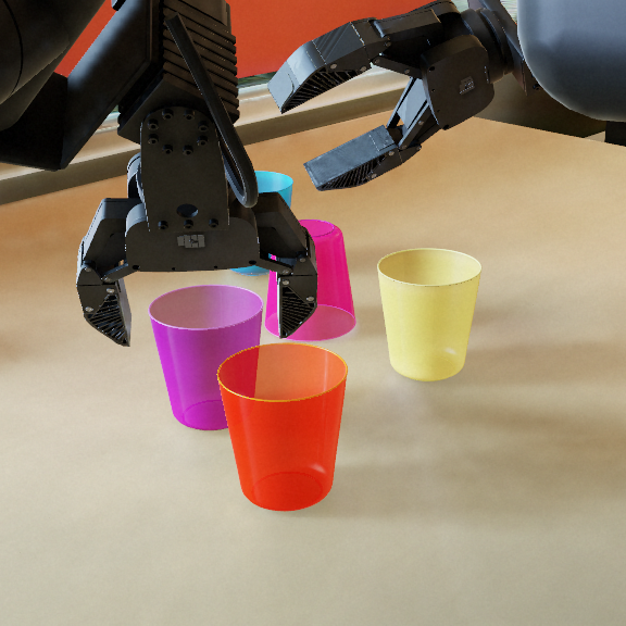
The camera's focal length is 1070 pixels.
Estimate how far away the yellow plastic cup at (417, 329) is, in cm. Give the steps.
Actual size: about 10.5 cm
Opposite edges: (409, 378), (433, 247)
Apparent size = sqrt((433 - 409)^2 + (378 - 247)^2) = 133 px
Distance from the camera = focal length * actual size / apparent size = 1070 * 10.5 / 133 = 84.5 cm
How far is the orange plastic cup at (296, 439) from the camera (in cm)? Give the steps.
Actual size: about 10.4 cm
Opposite edges: (276, 343), (310, 506)
Apparent size = sqrt((310 - 276)^2 + (506 - 343)^2) = 167 px
Distance from the camera = focal length * actual size / apparent size = 1070 * 10.4 / 167 = 66.6 cm
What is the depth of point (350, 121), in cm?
158.7
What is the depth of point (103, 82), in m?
0.515
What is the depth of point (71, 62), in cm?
129.2
